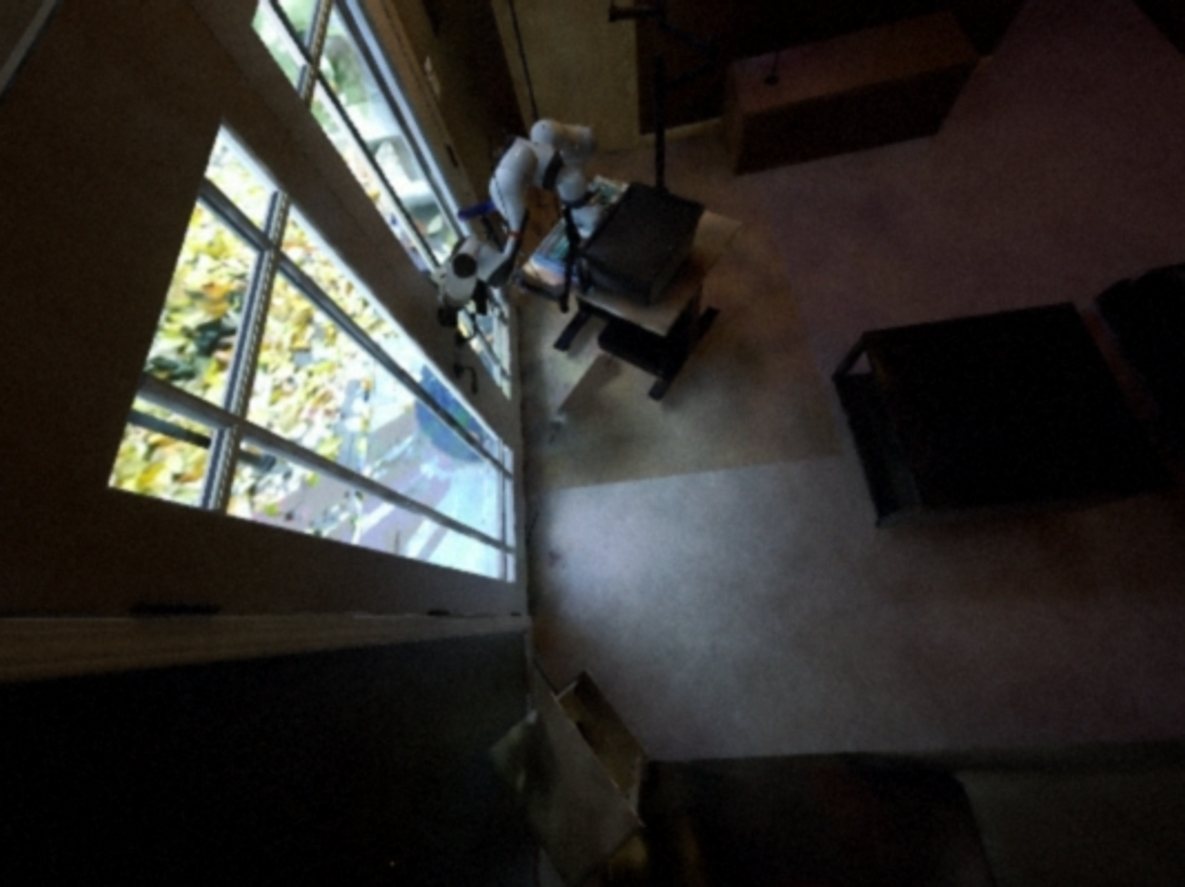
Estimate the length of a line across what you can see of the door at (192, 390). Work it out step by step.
Actual size ≈ 92.0 cm
Edge pixels: (191, 602), (196, 13)
Size in pixels = √((196 − 191)² + (602 − 13)²) = 589 px
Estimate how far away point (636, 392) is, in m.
2.501
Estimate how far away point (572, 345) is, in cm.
268.3
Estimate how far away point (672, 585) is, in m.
2.118
